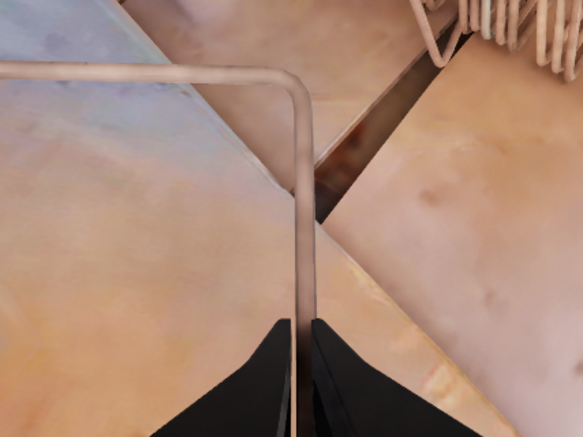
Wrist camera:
What's the additional depth of point (530, 318) compared with point (309, 126)?
Options: 0.039 m | 0.057 m | 0.118 m | 0.082 m
0.118 m
How far into the scene is point (75, 205), counting from the camera?
Options: 0.233 m | 0.413 m | 0.131 m
0.233 m
Along the viewing direction, how far away is point (239, 307)?
Options: 0.393 m | 0.222 m
0.222 m
Say whether point (436, 123) sits closer to the lens than point (86, 288) does.
Options: No | Yes
No
